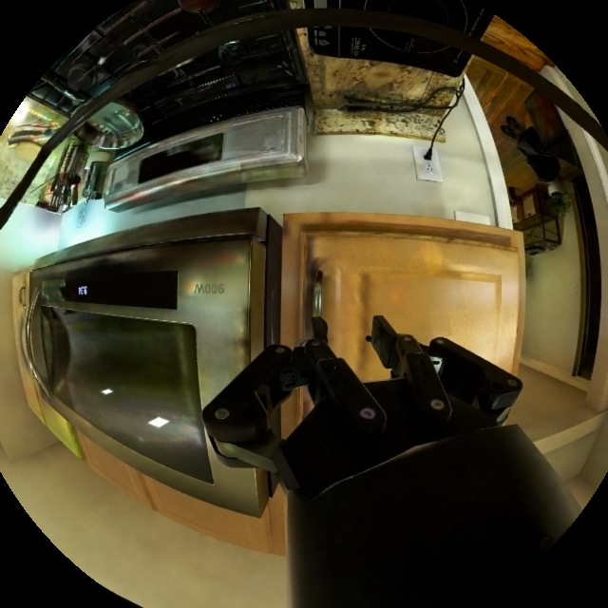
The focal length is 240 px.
Input: What distance is there between the microwave door near (117, 364) and the wall outlet near (427, 169)? Roughly is fine. Say it as you would aloud.
Output: eighty-four centimetres
Input: Check whether the distance from the camera to the surface at (257, 363) exceeds 20 centimetres.
Output: no
Input: Would you say the surface at (184, 413) is behind the wall outlet near (427, 169), depth-wise, from the camera's view?
Output: no
Input: Estimate the distance from the camera to the surface at (179, 172). Roughly is fine. Say it as you would aloud.
Output: fifty-three centimetres
Input: Is the microwave door near (117, 364) in excess of 16 centimetres from the lens?
Output: yes
Input: Quick one: depth of the surface at (209, 345)? Roughly is fine. Say it as you would aloud.
Output: twenty-four centimetres
Input: Of the surface at (239, 147) and the surface at (220, 366), which lies nearer to the camera?
Output: the surface at (220, 366)
Input: distance from camera to the surface at (219, 289)? Roughly is fine. Say it as you would aloud.
Output: twenty-three centimetres
